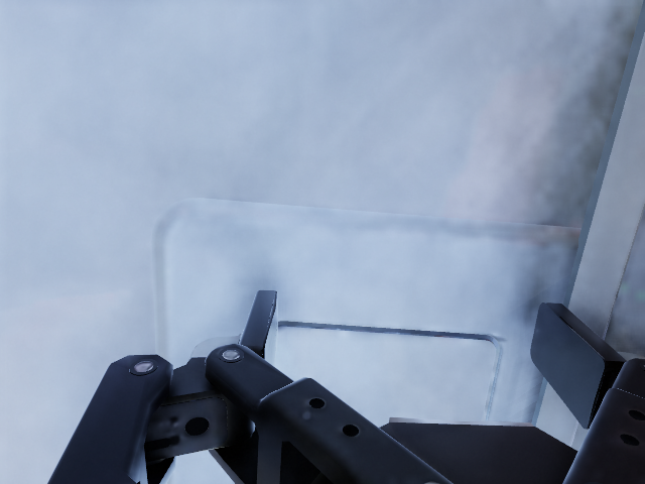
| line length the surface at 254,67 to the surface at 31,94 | 70 millimetres |
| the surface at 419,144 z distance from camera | 152 millimetres |
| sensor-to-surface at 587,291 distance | 154 millimetres |
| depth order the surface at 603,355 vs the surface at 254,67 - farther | the surface at 254,67 |
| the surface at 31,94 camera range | 147 millimetres |
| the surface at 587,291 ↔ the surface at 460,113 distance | 71 millimetres |
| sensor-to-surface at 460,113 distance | 149 millimetres |
